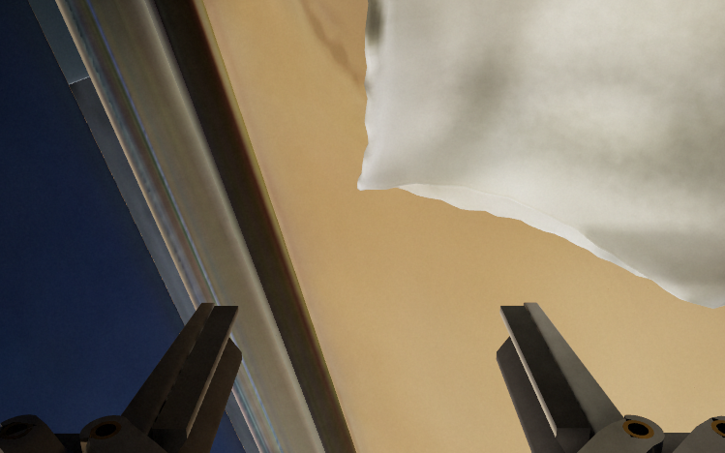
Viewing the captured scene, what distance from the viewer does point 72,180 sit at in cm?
41.2

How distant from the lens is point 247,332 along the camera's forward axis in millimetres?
524

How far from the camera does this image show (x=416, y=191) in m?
0.26

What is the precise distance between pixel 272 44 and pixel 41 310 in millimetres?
230

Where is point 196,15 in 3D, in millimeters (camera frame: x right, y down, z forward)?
(-114, -145, 427)

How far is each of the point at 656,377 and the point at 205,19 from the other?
0.36m

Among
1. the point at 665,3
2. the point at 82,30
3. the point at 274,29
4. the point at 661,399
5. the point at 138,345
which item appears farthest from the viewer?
the point at 138,345

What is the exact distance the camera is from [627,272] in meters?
0.30

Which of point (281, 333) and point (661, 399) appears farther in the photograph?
point (281, 333)

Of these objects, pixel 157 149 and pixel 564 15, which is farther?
pixel 157 149

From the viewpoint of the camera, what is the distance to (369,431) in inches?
23.08

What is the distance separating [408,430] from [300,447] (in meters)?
0.12

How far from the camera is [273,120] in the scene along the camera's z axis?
433 mm

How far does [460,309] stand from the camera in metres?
0.40

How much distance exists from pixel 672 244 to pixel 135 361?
0.40 metres

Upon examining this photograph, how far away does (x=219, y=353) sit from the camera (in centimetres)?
17.0

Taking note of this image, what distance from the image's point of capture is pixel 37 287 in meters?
0.41

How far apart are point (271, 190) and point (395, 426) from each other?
23.5 cm

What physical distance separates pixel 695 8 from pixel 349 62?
228 millimetres

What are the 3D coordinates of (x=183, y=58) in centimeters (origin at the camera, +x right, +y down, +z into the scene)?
(-12.3, -11.6, 43.0)

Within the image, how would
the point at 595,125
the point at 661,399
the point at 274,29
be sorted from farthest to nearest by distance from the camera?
the point at 274,29 > the point at 661,399 > the point at 595,125

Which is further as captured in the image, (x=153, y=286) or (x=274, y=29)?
(x=153, y=286)

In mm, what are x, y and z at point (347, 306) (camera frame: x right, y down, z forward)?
(-12, 64, 496)
